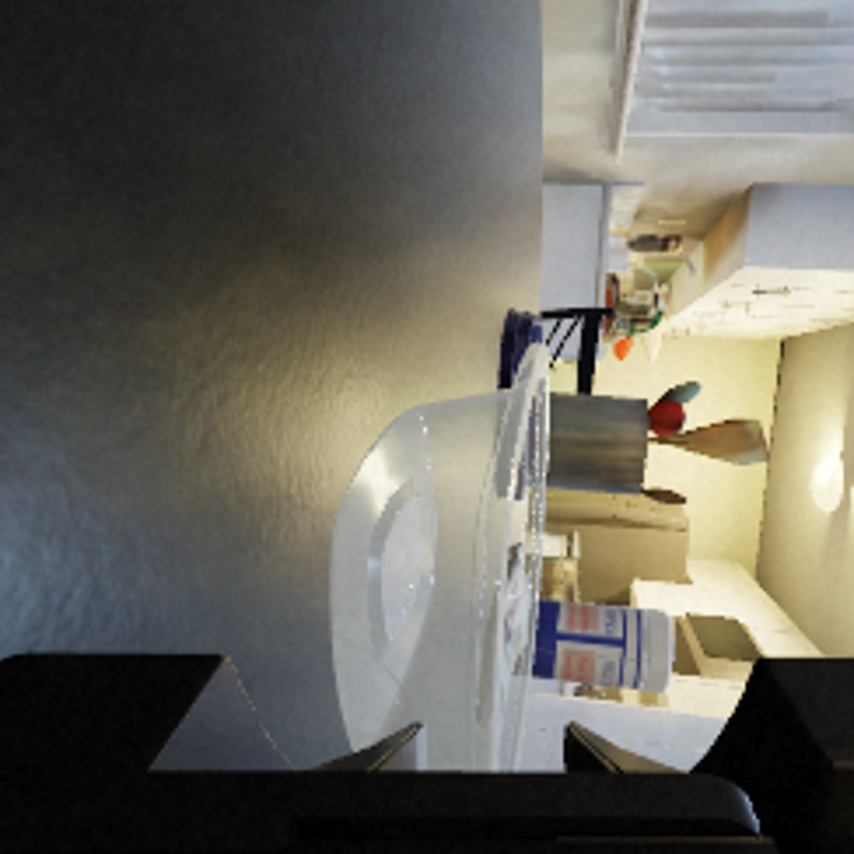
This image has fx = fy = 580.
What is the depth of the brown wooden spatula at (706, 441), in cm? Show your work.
Physical size ≈ 13.7 cm
Opposite edges: (647, 441), (765, 441)
Size in pixels = 765 - 647 = 118 px
Distance = focal length · physical size / size in pixels = 580 · 13.7 / 118 = 67.3 cm
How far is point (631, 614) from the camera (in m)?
0.75
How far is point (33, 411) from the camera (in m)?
0.07
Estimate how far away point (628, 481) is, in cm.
74.0
